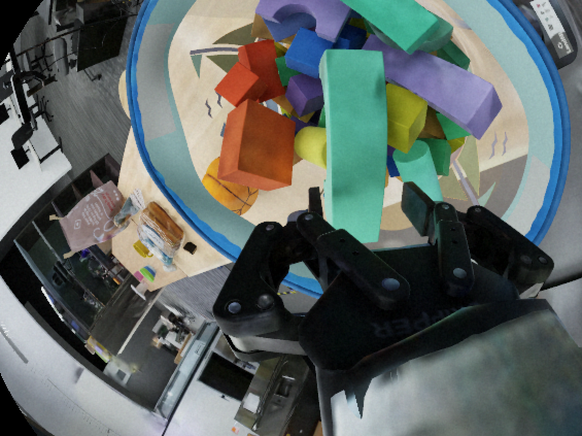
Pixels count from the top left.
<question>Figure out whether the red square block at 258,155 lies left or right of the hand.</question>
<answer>left</answer>
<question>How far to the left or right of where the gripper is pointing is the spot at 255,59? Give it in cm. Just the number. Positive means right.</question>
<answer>-9</answer>
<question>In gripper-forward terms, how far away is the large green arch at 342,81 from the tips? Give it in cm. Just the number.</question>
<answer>1</answer>
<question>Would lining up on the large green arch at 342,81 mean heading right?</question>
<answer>no</answer>
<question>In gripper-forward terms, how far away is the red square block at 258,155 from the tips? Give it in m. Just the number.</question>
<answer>0.07</answer>
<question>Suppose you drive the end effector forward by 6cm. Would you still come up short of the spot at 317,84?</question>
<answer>yes</answer>
